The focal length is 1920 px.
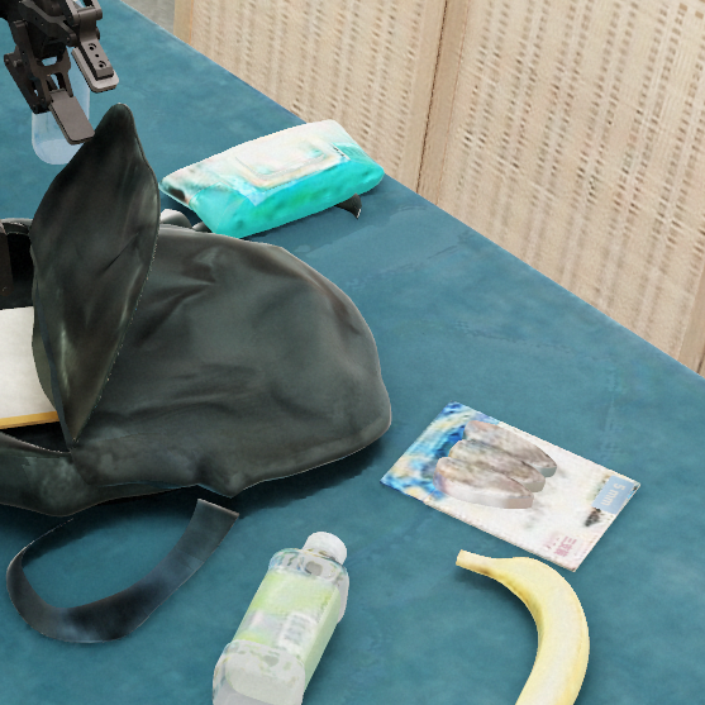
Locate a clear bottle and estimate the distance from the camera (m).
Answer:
(311, 610), 1.302 m

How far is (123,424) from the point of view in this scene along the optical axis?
4.580 ft

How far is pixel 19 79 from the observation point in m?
1.515

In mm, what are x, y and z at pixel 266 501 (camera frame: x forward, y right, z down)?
(1463, -66, 114)

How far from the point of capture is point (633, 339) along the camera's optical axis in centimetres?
168.2

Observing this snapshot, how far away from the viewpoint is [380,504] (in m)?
1.475

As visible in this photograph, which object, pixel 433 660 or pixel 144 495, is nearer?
pixel 433 660

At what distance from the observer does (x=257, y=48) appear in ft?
8.671

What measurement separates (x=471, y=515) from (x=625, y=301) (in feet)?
3.046

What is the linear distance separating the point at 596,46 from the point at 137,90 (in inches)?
23.19

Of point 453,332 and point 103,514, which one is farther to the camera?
point 453,332

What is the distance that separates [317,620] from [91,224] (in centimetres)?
37.1

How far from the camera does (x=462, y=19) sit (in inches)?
92.86

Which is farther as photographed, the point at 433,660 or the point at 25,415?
the point at 25,415

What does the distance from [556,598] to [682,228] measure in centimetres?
96.0

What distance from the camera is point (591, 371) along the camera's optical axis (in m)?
1.639

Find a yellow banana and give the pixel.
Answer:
[568,656]

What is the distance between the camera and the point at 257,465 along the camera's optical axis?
1.431 meters

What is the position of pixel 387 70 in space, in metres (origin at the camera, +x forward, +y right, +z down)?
(2.488, 0.046, -0.365)
